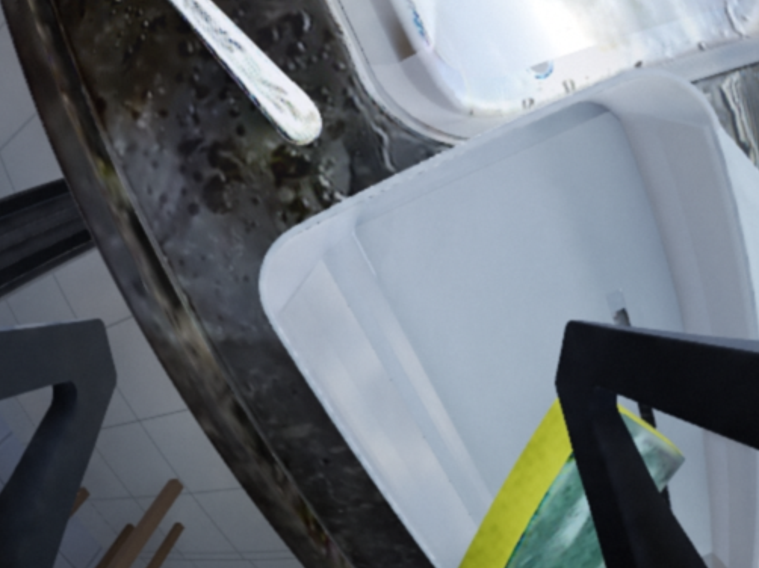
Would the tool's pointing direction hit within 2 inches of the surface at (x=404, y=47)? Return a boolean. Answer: false
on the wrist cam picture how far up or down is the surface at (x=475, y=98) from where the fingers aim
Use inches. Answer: up by 1.8 inches
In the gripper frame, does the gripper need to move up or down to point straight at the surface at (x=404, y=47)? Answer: up
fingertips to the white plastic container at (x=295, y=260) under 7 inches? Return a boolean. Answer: true
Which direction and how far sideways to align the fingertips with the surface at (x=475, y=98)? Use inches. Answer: right by 2.9 inches
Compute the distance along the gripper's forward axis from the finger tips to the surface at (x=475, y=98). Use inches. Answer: about 8.9 inches
